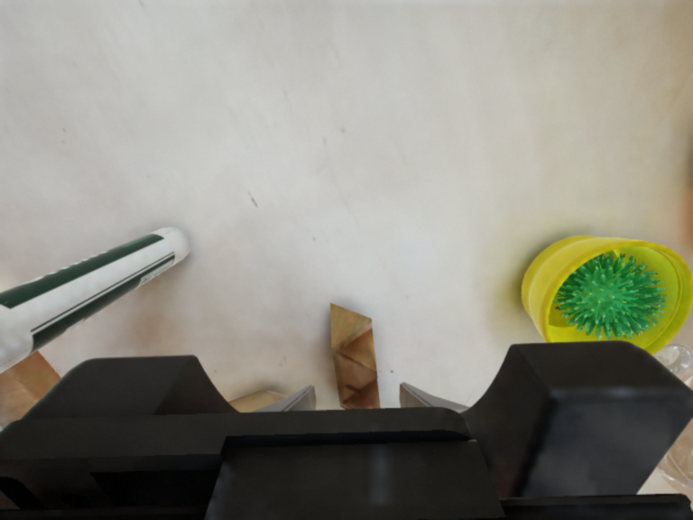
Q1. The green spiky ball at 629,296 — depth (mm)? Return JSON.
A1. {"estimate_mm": 126}

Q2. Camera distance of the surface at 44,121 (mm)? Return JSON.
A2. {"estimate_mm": 140}

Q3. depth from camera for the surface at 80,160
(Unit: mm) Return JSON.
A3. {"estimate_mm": 145}

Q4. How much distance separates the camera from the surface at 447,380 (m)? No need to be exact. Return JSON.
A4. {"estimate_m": 0.18}

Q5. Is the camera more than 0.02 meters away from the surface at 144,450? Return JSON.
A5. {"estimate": true}

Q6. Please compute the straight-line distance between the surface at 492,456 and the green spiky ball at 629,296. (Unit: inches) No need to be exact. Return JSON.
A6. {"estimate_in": 4}

